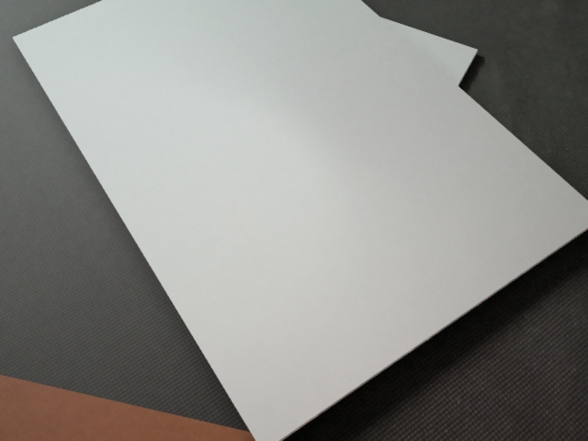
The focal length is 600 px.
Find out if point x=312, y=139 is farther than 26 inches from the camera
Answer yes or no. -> No
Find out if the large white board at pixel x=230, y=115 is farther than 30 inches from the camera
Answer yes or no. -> No
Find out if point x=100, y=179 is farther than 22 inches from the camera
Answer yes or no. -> No
